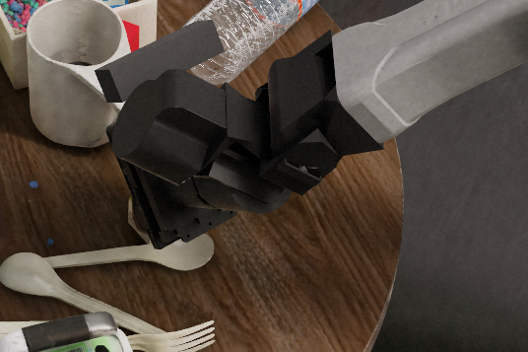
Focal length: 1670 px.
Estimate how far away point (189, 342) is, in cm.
125.9
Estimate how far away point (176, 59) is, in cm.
118.4
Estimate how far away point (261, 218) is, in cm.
135.4
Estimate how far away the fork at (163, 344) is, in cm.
127.3
